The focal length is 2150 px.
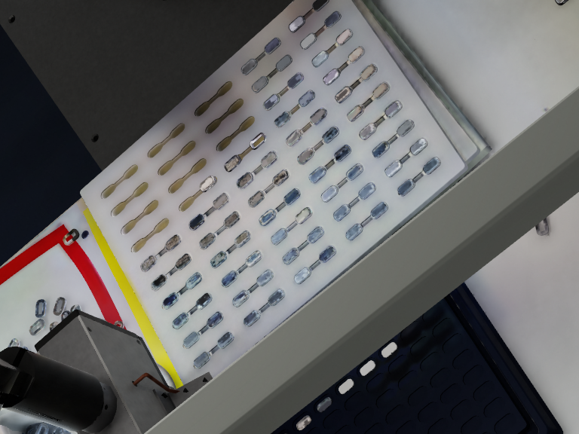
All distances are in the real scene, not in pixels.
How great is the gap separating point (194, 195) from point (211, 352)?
13.4cm

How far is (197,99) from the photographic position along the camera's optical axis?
1758 mm

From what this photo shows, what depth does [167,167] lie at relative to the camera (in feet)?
5.76

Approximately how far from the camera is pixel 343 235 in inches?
64.85

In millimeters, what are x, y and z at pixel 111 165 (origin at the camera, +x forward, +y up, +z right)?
(1786, 43, -148)

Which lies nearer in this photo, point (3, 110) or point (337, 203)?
point (337, 203)

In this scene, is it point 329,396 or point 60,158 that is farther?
point 60,158

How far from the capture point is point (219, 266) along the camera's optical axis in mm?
1699

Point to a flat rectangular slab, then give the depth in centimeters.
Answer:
(216, 254), 170.4 centimeters

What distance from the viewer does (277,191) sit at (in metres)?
1.69

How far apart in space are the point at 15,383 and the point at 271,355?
609 mm

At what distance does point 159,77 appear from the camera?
2310mm

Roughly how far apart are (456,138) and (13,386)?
0.41m

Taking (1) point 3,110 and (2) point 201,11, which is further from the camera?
(1) point 3,110

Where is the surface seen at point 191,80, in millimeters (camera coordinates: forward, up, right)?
(2286, 145, -104)

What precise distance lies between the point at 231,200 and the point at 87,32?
0.72m

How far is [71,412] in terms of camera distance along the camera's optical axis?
1465mm

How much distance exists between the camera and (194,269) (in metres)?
1.71
